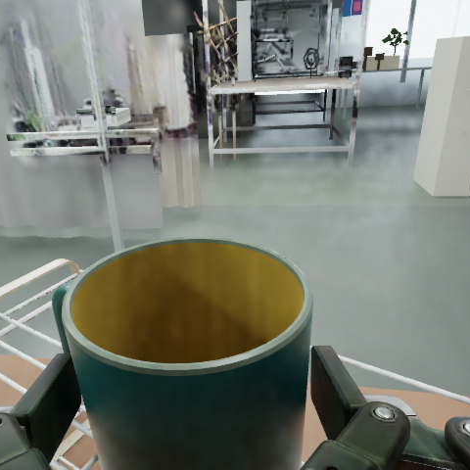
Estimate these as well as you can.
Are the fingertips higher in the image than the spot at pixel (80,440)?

yep

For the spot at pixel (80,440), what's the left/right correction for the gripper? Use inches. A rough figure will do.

5 to the left

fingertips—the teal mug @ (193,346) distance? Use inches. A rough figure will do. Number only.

1

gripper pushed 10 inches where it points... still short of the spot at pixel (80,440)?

nope

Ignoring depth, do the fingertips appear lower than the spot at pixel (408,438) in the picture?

nope

